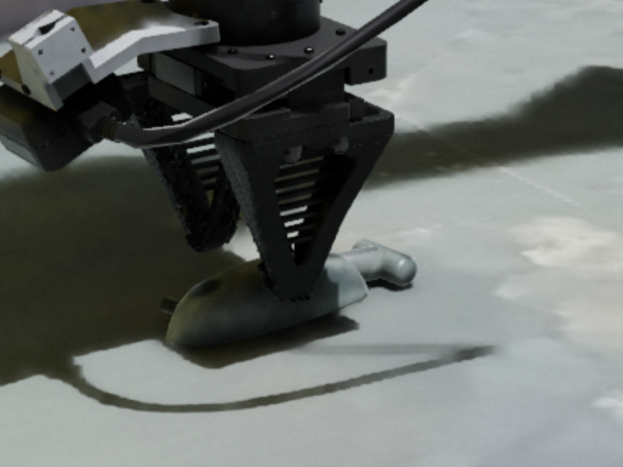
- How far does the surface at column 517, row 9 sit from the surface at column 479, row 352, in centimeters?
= 52.7
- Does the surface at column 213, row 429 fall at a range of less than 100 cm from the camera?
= yep
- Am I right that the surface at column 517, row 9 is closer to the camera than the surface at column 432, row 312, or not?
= nope
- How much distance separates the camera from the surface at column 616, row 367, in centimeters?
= 73.2
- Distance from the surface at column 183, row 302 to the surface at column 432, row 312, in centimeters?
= 10.0
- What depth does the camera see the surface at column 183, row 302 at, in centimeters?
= 76.4
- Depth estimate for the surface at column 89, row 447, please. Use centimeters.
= 68.3
